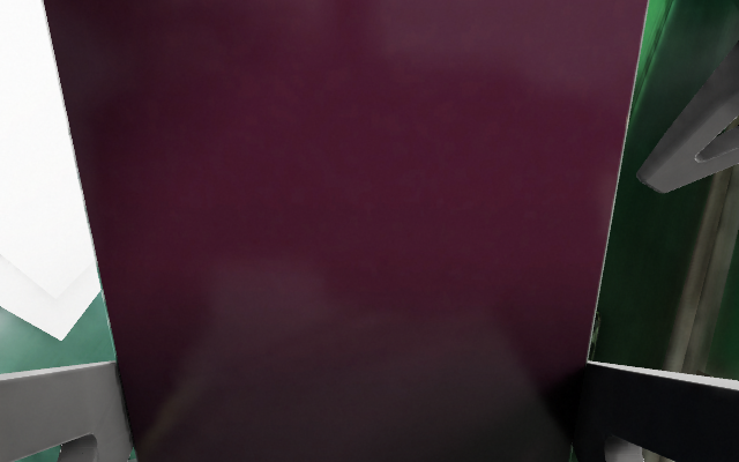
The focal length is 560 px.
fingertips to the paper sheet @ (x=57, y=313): 7.4 inches
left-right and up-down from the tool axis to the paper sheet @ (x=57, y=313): 5.1 inches left; 1.3 inches down
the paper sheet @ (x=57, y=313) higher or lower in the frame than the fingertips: higher
